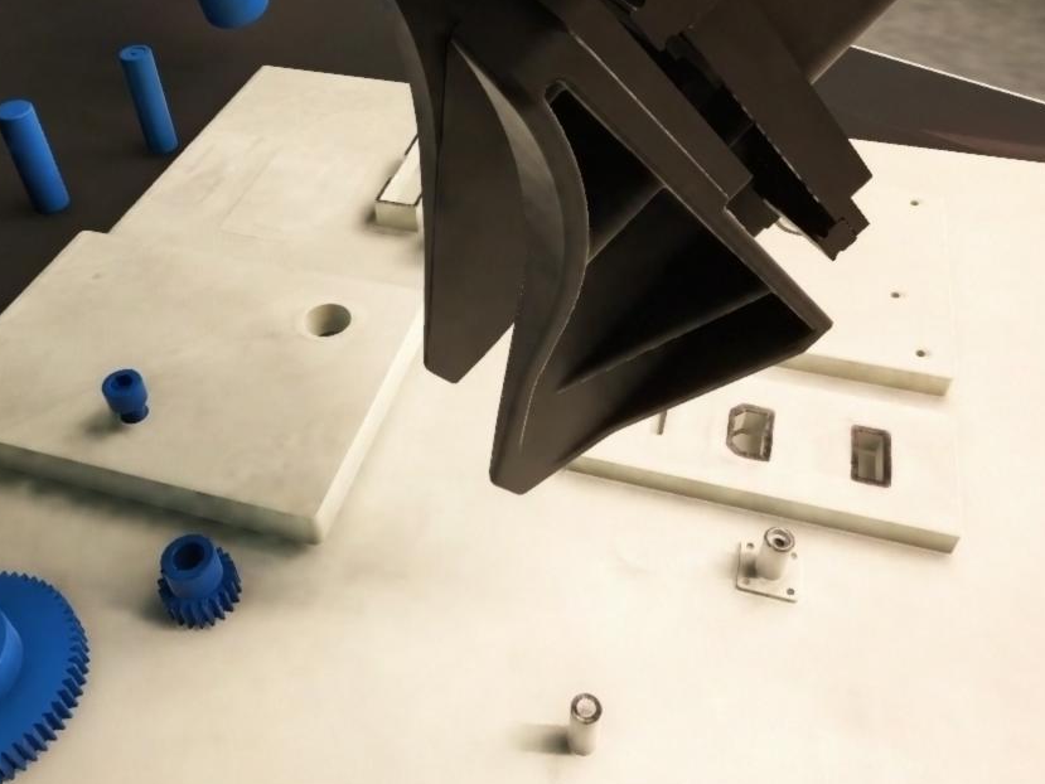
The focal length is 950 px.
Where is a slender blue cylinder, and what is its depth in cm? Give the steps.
Location: (143, 67)
Edge pixels: (132, 45), (163, 153)
Size in the image = √((163 - 132)² + (153 - 45)²) = 112 px
True size ≈ 5.1 cm
Distance = focal length · true size / size in the image = 950 · 5.1 / 112 = 43.3 cm
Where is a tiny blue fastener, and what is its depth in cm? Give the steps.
Location: (120, 387)
Edge pixels: (117, 371), (137, 422)
Size in the image = √((137 - 117)² + (422 - 371)²) = 55 px
True size ≈ 1.8 cm
Distance = focal length · true size / size in the image = 950 · 1.8 / 55 = 31.1 cm
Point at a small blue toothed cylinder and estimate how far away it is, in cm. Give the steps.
Location: (196, 598)
Edge pixels: (176, 539), (215, 617)
Size in the image = √((215 - 176)² + (617 - 539)²) = 87 px
True size ≈ 2.6 cm
Distance = focal length · true size / size in the image = 950 · 2.6 / 87 = 28.4 cm
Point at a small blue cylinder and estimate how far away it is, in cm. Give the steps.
Location: (25, 136)
Edge pixels: (9, 100), (54, 213)
Size in the image = √((54 - 9)² + (213 - 100)²) = 122 px
True size ≈ 5.2 cm
Distance = focal length · true size / size in the image = 950 · 5.2 / 122 = 40.5 cm
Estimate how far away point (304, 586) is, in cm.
28.2
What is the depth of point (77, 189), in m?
0.446
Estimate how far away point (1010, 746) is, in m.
0.241
